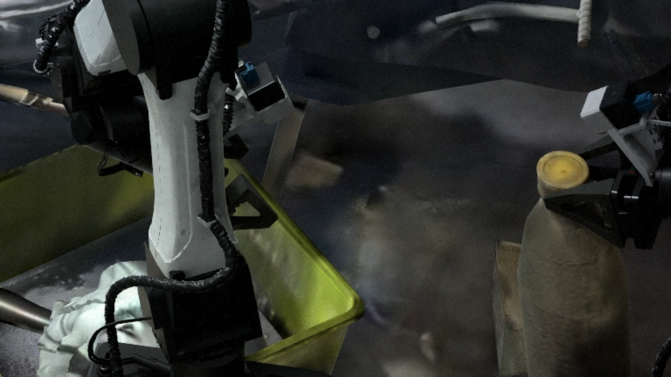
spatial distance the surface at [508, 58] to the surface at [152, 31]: 2 ft
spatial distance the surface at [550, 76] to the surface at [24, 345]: 2 ft
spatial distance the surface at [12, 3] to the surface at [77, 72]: 1 ft
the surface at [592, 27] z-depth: 8 ft
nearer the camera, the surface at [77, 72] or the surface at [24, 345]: the surface at [77, 72]
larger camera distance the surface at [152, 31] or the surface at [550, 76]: the surface at [550, 76]
